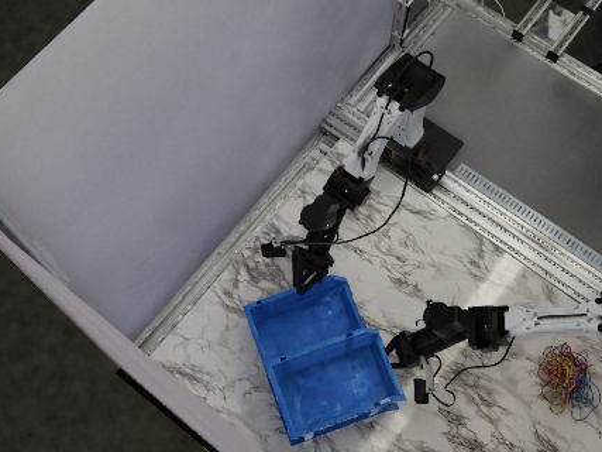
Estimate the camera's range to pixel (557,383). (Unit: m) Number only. 1.69
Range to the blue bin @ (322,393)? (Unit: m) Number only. 1.60
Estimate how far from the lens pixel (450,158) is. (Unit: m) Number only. 1.92
